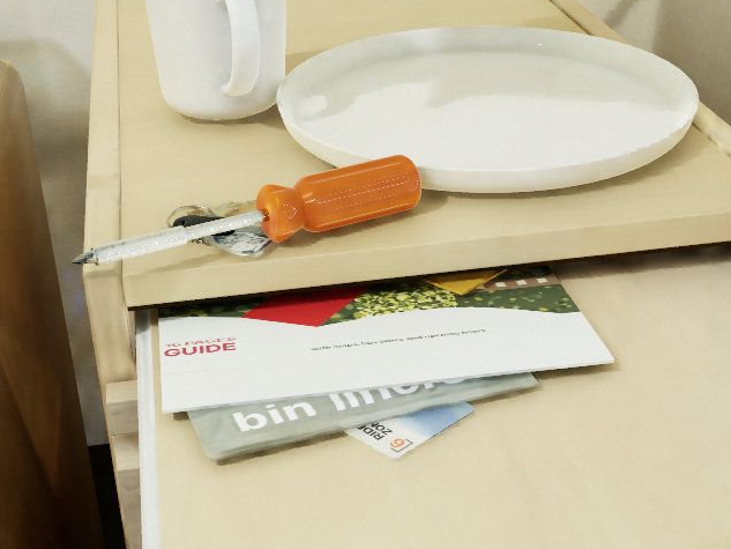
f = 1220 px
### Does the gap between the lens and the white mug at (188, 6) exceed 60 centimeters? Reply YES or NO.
YES

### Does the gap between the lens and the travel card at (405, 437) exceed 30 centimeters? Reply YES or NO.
YES

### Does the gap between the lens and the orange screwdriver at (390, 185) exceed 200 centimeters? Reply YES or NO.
NO

